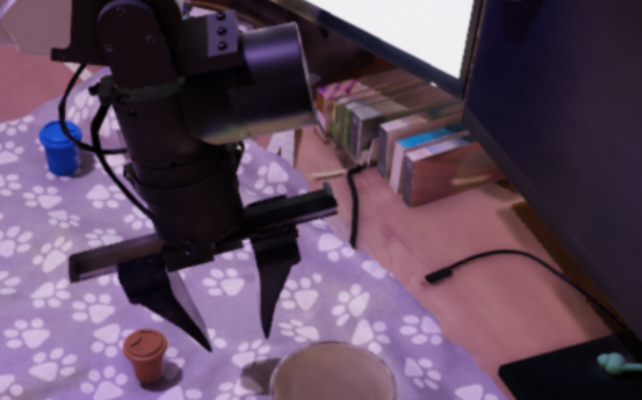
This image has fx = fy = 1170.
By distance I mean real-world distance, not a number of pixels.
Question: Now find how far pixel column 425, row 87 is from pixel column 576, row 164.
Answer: approx. 13in

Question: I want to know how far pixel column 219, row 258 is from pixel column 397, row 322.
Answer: approx. 7in

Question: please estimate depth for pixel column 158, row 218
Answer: approx. 27in

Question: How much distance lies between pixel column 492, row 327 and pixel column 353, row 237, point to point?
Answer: approx. 6in

